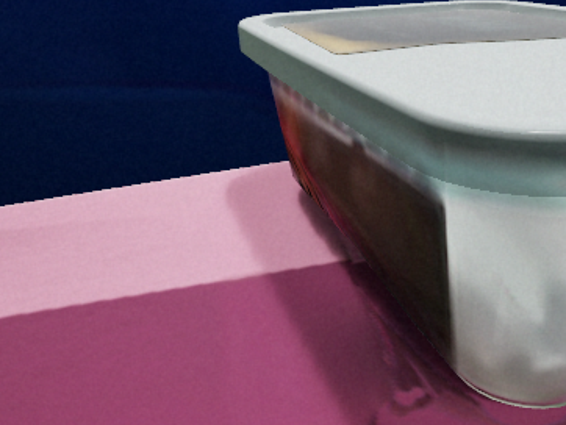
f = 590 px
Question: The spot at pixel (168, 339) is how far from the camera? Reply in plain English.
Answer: The spot at pixel (168, 339) sits 0.140 m from the camera.

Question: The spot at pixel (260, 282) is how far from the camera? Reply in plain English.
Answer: The spot at pixel (260, 282) sits 0.160 m from the camera.

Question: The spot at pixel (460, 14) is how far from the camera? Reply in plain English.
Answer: The spot at pixel (460, 14) sits 0.211 m from the camera.

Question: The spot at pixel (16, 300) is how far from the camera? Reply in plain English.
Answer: The spot at pixel (16, 300) sits 0.163 m from the camera.

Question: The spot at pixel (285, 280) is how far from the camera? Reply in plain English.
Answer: The spot at pixel (285, 280) sits 0.159 m from the camera.

